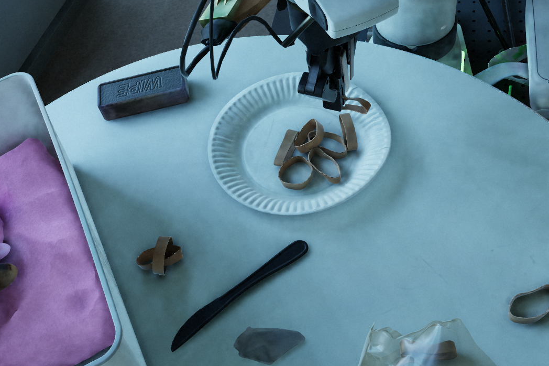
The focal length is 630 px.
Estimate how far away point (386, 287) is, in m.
0.66
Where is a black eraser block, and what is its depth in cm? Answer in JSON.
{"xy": [176, 87], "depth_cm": 86.9}
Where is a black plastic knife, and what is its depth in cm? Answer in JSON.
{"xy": [295, 247], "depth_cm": 71.1}
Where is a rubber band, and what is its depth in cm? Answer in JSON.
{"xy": [310, 146], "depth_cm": 77.3}
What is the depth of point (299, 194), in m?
0.76
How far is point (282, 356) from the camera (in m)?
0.64
